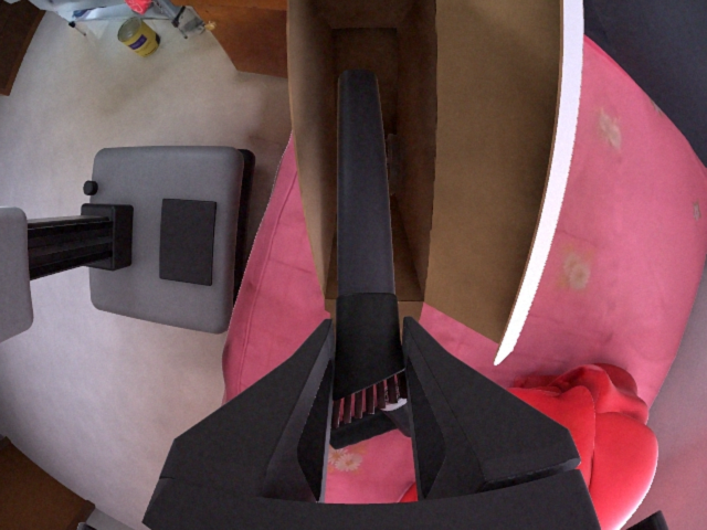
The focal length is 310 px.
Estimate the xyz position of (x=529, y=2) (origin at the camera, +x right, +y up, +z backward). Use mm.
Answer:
(56, 84, -64)

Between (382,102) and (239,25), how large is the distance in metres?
0.538

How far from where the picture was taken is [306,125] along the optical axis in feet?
0.461

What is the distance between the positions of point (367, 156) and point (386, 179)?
0.012 metres

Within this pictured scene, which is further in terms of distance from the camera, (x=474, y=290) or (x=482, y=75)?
(x=474, y=290)

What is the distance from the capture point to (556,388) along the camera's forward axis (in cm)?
35.6

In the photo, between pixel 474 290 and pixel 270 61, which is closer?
pixel 474 290

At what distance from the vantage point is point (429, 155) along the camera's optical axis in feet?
0.444

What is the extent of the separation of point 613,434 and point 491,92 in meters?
0.480

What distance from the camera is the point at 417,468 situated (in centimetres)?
8.4

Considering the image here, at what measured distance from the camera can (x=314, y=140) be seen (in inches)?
6.33

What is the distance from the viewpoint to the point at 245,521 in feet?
0.105

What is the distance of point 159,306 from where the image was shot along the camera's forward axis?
2.296ft

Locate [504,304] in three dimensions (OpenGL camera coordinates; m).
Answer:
(0.067, -0.017, -0.128)

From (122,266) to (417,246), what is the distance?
0.754 metres

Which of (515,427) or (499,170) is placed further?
(499,170)

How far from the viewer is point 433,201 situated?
0.444ft
